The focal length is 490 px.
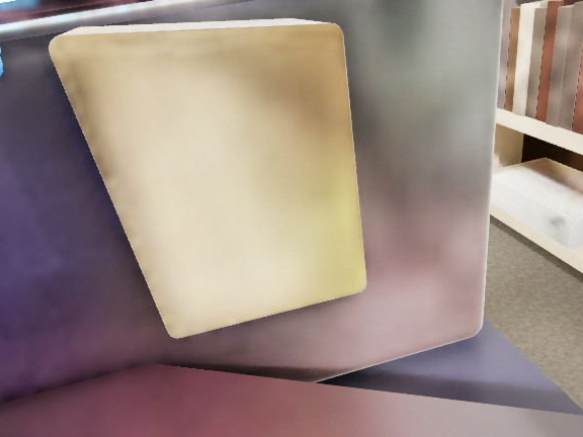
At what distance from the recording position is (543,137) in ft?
4.228

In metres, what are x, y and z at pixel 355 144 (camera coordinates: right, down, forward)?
(0.014, -0.017, 0.109)

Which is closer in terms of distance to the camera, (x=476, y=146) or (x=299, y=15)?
(x=299, y=15)

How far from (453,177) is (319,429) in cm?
6.6

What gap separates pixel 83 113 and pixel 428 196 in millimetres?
82

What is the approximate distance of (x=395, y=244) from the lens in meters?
0.123

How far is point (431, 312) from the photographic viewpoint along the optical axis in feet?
0.446

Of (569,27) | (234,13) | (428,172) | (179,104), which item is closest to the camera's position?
(179,104)

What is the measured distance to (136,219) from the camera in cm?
7.6

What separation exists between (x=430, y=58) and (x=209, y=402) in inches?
3.47

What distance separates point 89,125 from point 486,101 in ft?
0.287

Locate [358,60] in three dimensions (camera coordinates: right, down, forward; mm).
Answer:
(14, -33, 101)

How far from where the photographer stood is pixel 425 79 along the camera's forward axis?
0.107m

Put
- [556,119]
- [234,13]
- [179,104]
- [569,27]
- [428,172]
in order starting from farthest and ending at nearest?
[556,119] > [569,27] > [428,172] > [234,13] > [179,104]

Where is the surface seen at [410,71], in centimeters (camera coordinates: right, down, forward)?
(2.6, -3.2, 10.6)

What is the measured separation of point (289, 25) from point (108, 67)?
2.7 cm

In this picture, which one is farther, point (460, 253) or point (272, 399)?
point (460, 253)

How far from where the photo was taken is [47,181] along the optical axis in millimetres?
94

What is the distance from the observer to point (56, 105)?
0.293 feet

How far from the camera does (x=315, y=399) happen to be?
0.101 meters

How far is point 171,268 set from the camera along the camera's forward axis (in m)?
0.081

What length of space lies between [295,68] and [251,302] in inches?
1.65

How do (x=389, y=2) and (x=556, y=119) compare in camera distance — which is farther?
(x=556, y=119)
